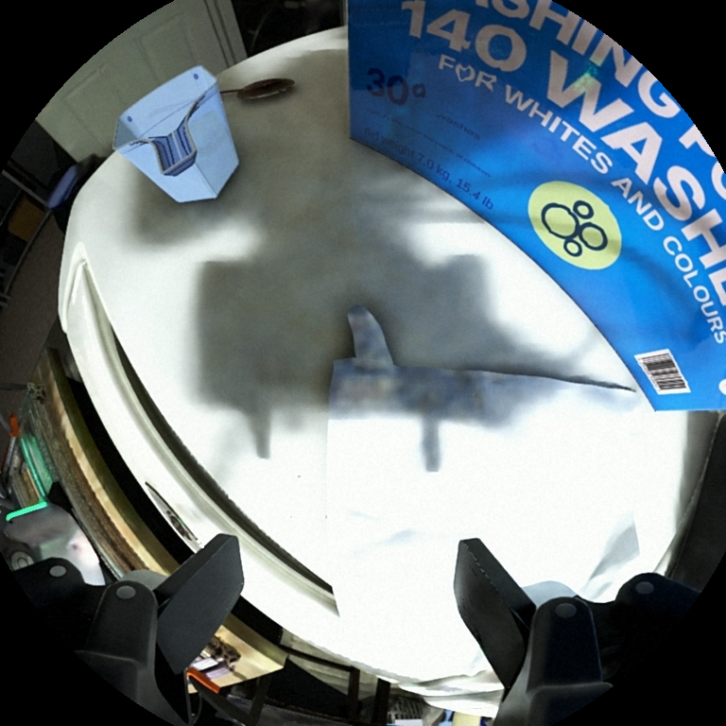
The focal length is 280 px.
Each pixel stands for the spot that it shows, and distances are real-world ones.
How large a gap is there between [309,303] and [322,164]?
95 millimetres

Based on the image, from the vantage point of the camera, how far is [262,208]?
13.8 centimetres

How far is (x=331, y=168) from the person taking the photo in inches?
5.58

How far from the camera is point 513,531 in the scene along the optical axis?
105 millimetres

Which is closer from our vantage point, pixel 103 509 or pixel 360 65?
pixel 360 65

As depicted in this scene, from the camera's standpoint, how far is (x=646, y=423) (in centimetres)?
12.2

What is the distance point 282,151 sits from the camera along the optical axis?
5.69 inches

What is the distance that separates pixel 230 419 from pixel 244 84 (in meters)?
0.309

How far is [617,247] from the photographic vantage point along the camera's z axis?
0.263 ft

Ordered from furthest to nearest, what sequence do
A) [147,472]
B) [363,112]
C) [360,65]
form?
[147,472] → [363,112] → [360,65]

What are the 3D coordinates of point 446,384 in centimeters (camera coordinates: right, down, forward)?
(3.8, 1.0, 12.2)

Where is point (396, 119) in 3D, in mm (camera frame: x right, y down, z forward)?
(18, -131, 111)

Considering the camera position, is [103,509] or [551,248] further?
[103,509]

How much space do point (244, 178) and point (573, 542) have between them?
30.0cm

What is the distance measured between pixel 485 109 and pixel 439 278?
86 mm

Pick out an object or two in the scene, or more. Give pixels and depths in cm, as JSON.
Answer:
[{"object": "blue scoop", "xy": [196, 136], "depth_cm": 9.4}]

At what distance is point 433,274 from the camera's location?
13.2cm

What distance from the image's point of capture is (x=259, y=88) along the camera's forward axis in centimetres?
15.7
